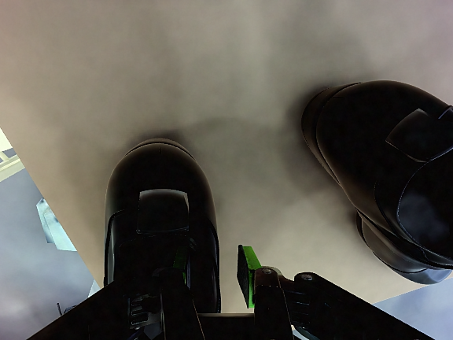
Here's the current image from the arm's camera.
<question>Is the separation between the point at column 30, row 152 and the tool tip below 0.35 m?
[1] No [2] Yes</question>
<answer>[2]</answer>
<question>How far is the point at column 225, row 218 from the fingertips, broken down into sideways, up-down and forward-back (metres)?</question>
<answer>Right: 0.014 m, up: 0.015 m, forward: 0.063 m</answer>
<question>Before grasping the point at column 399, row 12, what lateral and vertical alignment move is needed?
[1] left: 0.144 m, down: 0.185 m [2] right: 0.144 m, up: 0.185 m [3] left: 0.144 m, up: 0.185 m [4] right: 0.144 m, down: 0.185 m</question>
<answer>[2]</answer>
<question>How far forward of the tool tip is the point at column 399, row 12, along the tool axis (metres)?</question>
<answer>0.022 m</answer>
